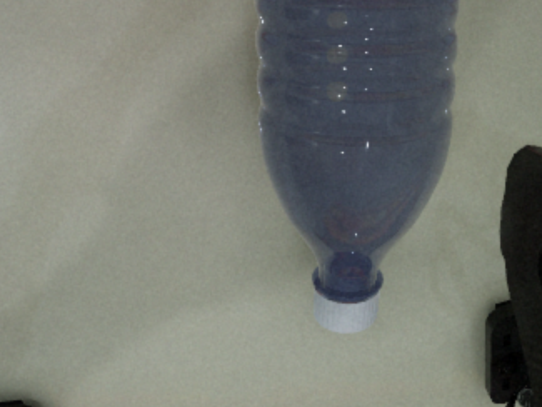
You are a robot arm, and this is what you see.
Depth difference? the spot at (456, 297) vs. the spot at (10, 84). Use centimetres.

7.7 centimeters

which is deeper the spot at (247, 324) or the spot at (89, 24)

The spot at (247, 324)

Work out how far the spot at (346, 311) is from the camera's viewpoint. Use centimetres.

28.4 centimeters

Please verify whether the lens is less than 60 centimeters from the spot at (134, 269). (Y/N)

Y

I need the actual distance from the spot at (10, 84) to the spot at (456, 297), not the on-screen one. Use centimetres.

25.6 centimeters

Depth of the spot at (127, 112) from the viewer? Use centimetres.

28.9 centimeters

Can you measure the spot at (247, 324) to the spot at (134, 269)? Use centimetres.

6.8 centimeters

